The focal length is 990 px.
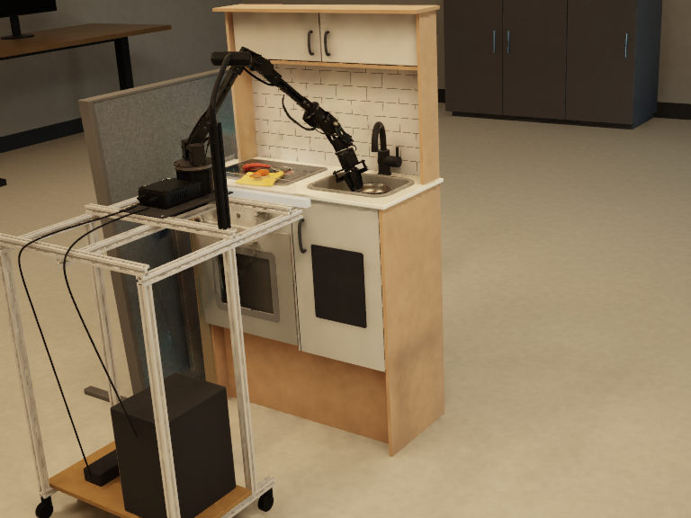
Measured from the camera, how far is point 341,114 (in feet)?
8.715

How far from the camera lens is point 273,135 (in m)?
2.815

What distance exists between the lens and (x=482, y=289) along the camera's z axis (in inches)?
143.68

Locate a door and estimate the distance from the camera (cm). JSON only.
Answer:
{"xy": [349, 294], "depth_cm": 246.9}

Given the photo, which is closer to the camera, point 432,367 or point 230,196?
point 230,196

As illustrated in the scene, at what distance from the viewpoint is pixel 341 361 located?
2.556 m

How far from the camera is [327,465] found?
253.2 cm

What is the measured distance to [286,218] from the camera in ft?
7.330

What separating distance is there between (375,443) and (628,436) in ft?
2.178

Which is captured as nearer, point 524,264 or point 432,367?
point 432,367

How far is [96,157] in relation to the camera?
2641 mm

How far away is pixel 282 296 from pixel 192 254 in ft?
2.008

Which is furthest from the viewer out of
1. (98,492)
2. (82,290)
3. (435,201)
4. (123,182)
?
(82,290)

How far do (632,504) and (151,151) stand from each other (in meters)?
1.575

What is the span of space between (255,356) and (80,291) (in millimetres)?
1301

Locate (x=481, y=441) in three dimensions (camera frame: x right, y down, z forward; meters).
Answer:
(0.360, 0.481, 2.607)

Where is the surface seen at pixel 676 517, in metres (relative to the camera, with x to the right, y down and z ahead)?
(0.751, 0.587, 2.240)

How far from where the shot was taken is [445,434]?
8.690 ft
